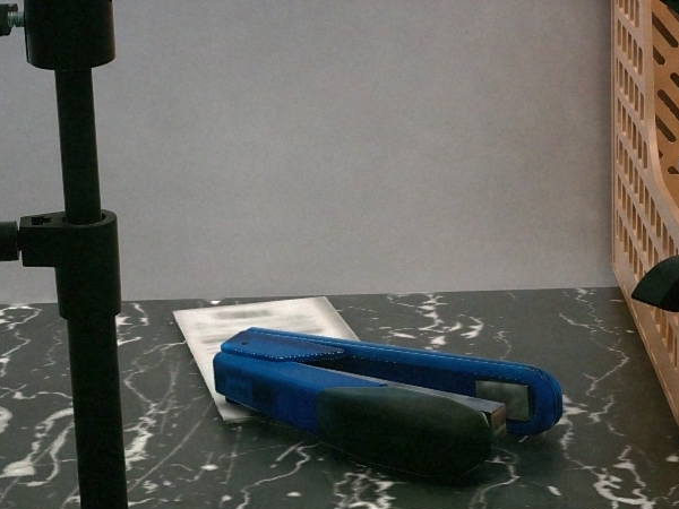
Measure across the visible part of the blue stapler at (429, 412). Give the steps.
True size ~ 14.9 cm
Endpoints: (215, 384), (548, 429)
Apparent size = sqrt((548 - 215)**2 + (429 - 384)**2) = 336 px
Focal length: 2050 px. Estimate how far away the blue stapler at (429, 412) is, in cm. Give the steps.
Depth = focal length * true size / apparent size = 2050 * 14.9 / 336 = 90.9 cm
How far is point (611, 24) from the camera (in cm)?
106.7
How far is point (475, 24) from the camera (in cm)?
107.6
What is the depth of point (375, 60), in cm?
108.5
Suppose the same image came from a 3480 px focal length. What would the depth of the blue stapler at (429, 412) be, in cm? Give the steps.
Depth = focal length * true size / apparent size = 3480 * 14.9 / 336 = 154.3 cm
